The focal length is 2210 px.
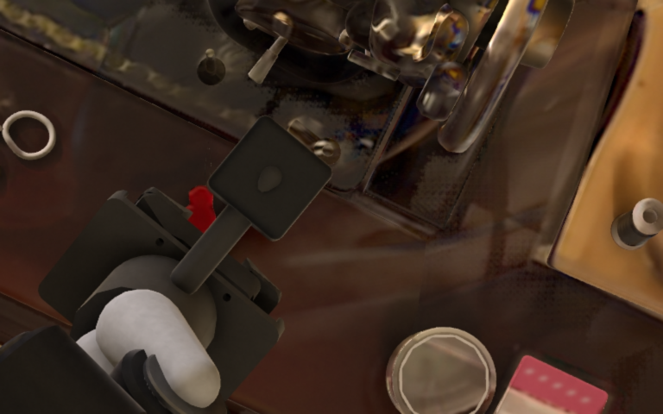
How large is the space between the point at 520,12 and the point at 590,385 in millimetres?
282

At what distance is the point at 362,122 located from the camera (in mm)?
1161

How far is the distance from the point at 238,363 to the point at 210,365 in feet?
0.35

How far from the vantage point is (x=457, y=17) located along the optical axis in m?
0.96

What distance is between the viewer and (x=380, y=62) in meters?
0.98

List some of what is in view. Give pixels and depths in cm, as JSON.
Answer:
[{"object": "dark grey thread spool", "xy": [631, 229], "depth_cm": 111.5}]

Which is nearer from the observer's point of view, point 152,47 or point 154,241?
point 154,241

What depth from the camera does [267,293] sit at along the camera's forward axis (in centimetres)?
104.2

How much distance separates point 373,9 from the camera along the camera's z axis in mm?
972

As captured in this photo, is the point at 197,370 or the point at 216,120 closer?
the point at 197,370

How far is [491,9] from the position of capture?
0.97m

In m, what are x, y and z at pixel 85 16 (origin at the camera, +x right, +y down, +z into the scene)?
(-0.129, -0.100, 1.156)

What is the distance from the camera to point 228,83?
3.798 ft

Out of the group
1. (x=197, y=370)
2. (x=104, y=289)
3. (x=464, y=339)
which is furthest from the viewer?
(x=464, y=339)

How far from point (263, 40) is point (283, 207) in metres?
0.18

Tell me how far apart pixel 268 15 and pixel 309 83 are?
0.485ft

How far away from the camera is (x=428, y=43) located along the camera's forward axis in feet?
3.15

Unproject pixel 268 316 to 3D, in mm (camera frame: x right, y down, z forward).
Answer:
(-29, 51, 1018)
